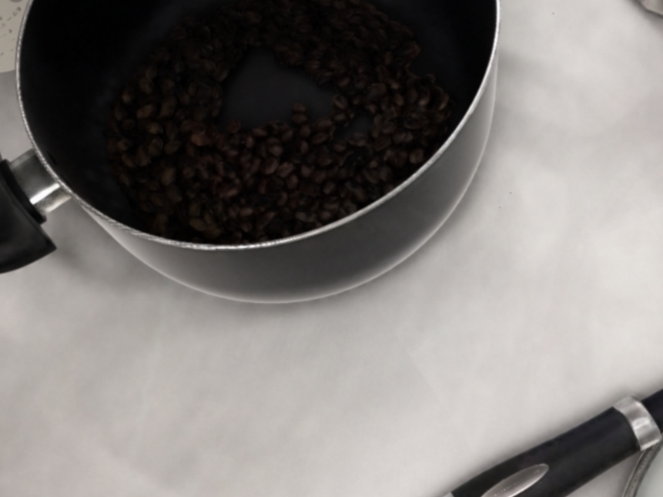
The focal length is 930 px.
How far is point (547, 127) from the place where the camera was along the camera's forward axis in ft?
1.74

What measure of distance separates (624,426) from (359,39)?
277mm

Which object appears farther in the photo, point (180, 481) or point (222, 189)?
point (222, 189)

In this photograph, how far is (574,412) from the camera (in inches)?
18.43

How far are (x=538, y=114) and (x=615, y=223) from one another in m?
0.08

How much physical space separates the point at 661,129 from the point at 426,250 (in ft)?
0.48

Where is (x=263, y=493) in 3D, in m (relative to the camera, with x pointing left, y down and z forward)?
(0.035, 0.125, 0.475)

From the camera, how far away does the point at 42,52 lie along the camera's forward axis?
1.632ft

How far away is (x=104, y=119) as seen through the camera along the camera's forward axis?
0.56 metres

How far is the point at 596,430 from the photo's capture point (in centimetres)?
43.6

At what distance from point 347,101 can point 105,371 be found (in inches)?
8.15

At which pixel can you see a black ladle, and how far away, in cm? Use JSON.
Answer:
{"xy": [540, 477], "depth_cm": 43.2}

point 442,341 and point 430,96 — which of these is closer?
point 442,341

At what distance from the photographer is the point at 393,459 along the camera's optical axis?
0.47 meters

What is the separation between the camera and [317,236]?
412 millimetres

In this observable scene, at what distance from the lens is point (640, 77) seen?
1.753 feet

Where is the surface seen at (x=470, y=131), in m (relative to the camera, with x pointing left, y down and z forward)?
(-0.064, -0.054, 0.434)
